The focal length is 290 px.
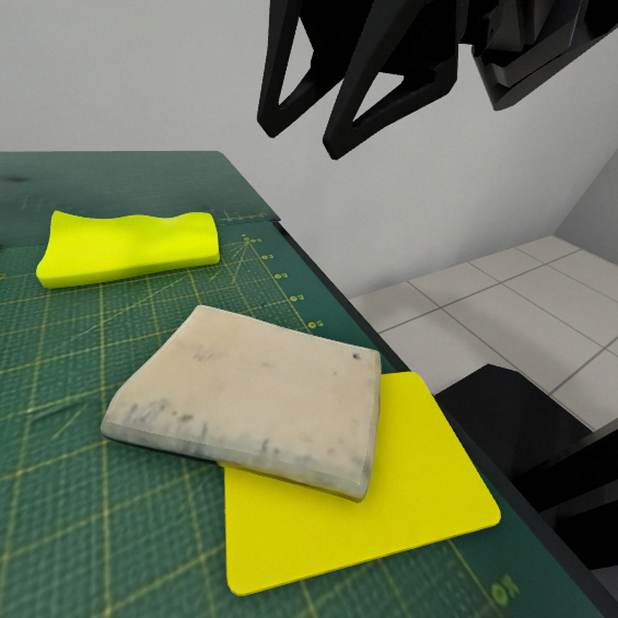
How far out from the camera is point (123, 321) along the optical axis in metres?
0.157

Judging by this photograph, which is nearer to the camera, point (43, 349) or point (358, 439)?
point (358, 439)

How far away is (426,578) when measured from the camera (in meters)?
0.095

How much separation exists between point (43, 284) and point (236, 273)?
109mm

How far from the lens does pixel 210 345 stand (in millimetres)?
137

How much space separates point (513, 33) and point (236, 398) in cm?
37.4

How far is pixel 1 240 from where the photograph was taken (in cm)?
19.6

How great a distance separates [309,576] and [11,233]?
0.275 metres

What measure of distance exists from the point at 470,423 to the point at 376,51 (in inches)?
31.79

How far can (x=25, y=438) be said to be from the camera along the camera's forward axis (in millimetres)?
110

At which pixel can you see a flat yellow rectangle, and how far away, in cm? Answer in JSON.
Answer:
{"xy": [444, 500], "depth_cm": 10.9}

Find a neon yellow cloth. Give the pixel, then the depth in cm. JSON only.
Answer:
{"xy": [100, 258], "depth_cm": 17.7}

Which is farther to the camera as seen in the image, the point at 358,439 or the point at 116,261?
the point at 116,261

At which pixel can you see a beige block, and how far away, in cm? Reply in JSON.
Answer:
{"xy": [287, 403], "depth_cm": 11.8}

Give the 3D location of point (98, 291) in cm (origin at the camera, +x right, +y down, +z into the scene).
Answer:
(-12.5, -1.0, 17.1)

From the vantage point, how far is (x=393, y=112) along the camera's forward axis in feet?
0.474

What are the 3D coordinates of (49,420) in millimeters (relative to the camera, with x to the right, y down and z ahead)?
(-103, 44, 115)

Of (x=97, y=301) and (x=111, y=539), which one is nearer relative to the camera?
(x=111, y=539)

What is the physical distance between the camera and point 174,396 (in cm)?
11.4

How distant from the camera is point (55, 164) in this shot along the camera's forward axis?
0.985 ft
